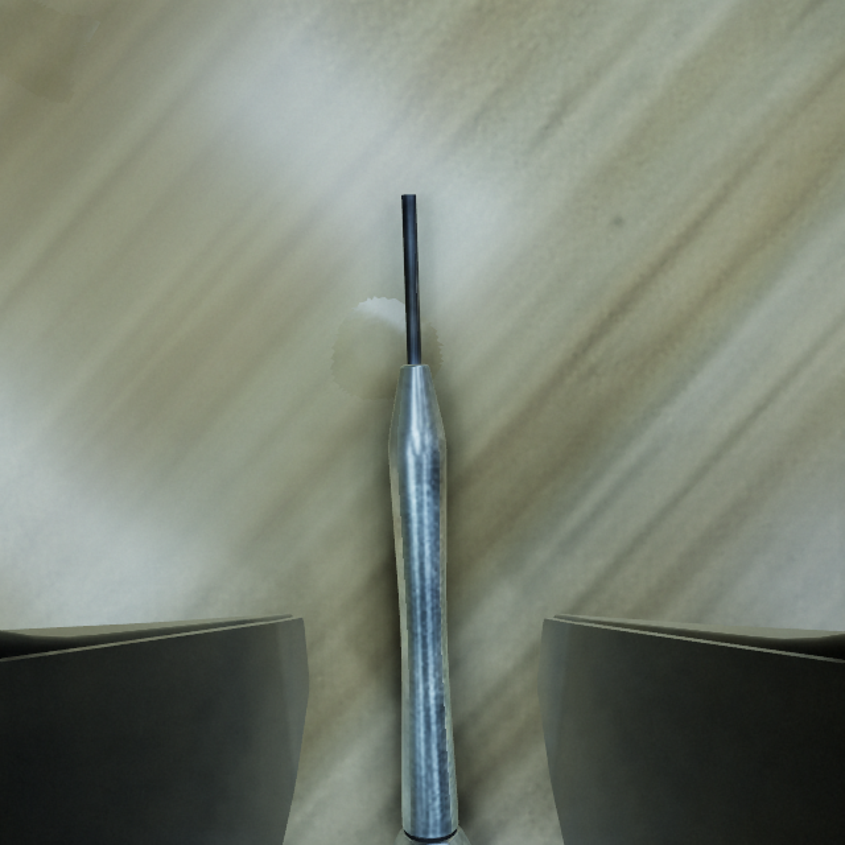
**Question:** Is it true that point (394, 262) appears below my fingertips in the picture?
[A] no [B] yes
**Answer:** [A]

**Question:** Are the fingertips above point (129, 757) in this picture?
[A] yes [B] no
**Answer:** [A]

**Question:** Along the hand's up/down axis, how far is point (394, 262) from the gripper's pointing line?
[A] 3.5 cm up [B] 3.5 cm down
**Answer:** [A]

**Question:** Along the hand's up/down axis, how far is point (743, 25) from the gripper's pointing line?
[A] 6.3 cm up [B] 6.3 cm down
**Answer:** [A]

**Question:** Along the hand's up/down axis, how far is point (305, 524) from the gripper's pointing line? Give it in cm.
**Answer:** 0.4 cm up

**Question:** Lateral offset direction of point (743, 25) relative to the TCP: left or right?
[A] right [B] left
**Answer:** [A]

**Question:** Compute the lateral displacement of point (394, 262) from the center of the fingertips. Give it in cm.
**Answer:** 0.4 cm left

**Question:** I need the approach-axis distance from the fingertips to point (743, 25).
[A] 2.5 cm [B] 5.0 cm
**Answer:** [B]

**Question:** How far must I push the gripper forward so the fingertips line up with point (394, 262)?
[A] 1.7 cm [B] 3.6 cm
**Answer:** [B]

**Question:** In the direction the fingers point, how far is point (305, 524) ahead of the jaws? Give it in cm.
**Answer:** 1.9 cm

